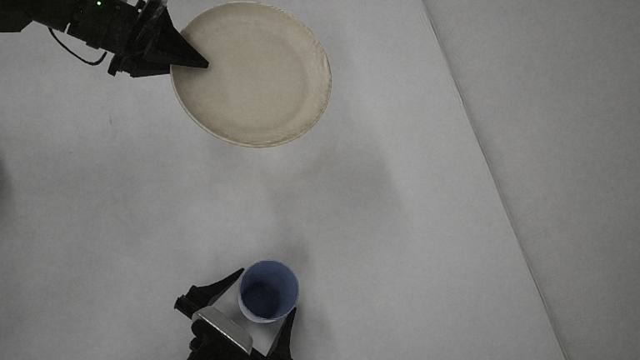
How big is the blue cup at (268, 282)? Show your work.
True size ≈ 8.0 cm
Endpoints: (268, 259), (268, 322)
Size in the image = 322 − 259 = 63 px
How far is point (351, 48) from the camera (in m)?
1.051
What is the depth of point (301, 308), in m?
0.872
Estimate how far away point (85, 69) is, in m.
0.929
